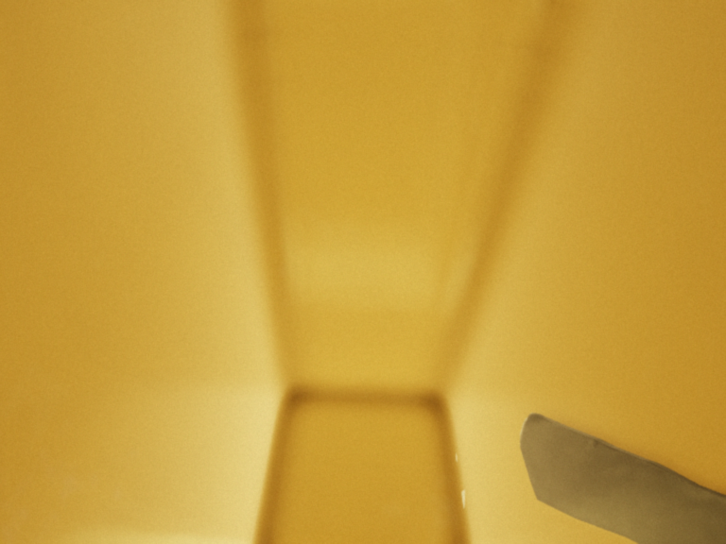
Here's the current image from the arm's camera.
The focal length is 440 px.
[INFO] camera proximity the spot at (440, 314) vs the spot at (596, 435): The spot at (596, 435)
[INFO] camera proximity the spot at (222, 256) vs the spot at (346, 216): The spot at (222, 256)
[INFO] camera proximity the spot at (318, 63) vs the spot at (201, 21): The spot at (201, 21)
[INFO] depth at the spot at (317, 46): 10 cm
[INFO] 3D distance between the spot at (440, 314) and the spot at (318, 63): 9 cm
